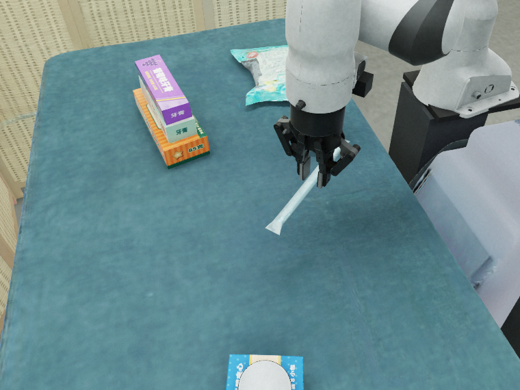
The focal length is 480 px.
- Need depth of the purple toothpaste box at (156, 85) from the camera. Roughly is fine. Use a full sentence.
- The estimated depth of the purple toothpaste box at (156, 85) from the camera is 94 centimeters.
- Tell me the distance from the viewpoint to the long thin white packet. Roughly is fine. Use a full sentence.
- In this image, the depth of the long thin white packet is roughly 74 centimeters.
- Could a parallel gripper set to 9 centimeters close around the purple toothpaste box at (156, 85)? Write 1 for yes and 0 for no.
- 1
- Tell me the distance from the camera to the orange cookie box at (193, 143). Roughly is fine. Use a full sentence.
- The orange cookie box at (193, 143) sits 94 centimeters from the camera.
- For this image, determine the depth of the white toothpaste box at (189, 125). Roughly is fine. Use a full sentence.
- Looking through the camera, the white toothpaste box at (189, 125) is about 93 centimeters away.
